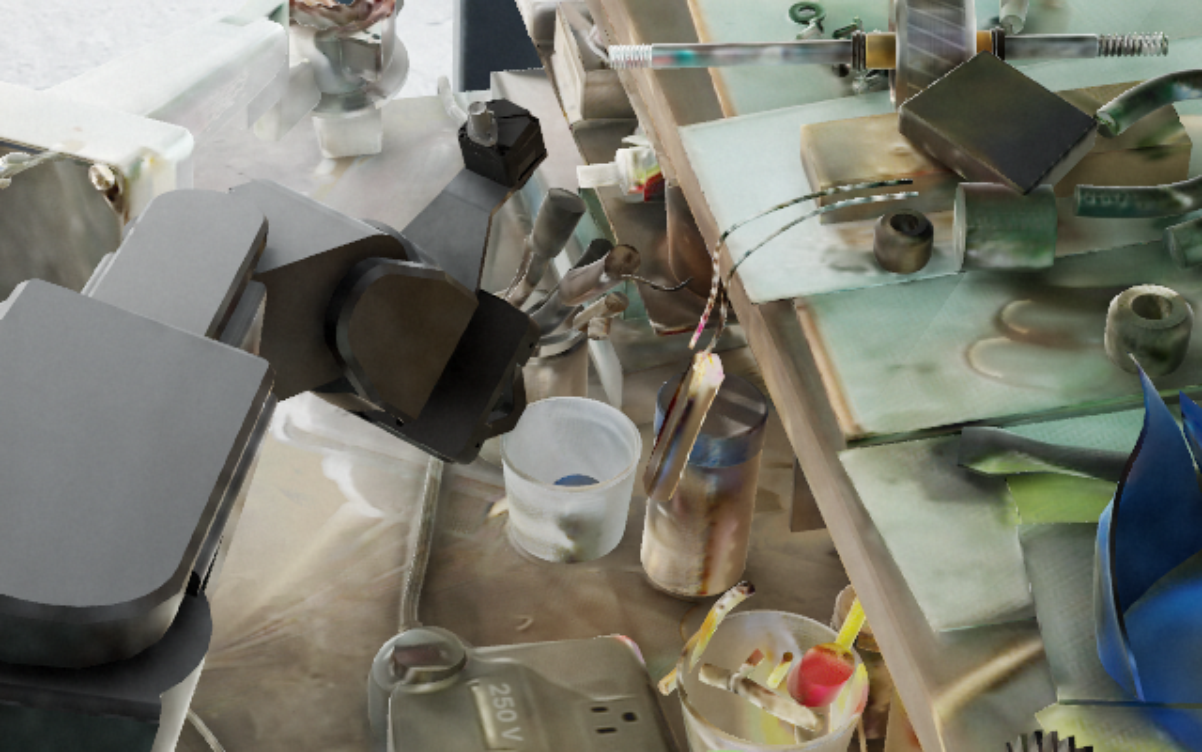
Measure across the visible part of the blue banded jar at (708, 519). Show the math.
True size ≈ 4.9 cm
Opposite edges: (646, 511), (750, 526)
Size in the image = √((750 − 646)² + (526 − 511)²) = 105 px
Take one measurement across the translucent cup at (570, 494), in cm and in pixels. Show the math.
True size ≈ 8.0 cm
Opposite edges: (570, 397), (570, 563)
Size in the image = 563 − 397 = 166 px
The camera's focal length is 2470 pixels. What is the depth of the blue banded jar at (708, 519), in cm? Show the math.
Distance from the camera = focal length × true size ÷ size in the image = 2470 × 4.9 ÷ 105 = 115.3 cm
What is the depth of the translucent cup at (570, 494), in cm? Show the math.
Distance from the camera = focal length × true size ÷ size in the image = 2470 × 8.0 ÷ 166 = 119.0 cm
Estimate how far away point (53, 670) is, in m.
0.602
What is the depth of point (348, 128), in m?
1.422
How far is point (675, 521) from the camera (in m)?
1.128
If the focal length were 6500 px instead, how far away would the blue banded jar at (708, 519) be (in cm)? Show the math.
Distance from the camera = focal length × true size ÷ size in the image = 6500 × 4.9 ÷ 105 = 303.3 cm
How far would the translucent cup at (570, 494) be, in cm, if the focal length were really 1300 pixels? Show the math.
Distance from the camera = focal length × true size ÷ size in the image = 1300 × 8.0 ÷ 166 = 62.7 cm
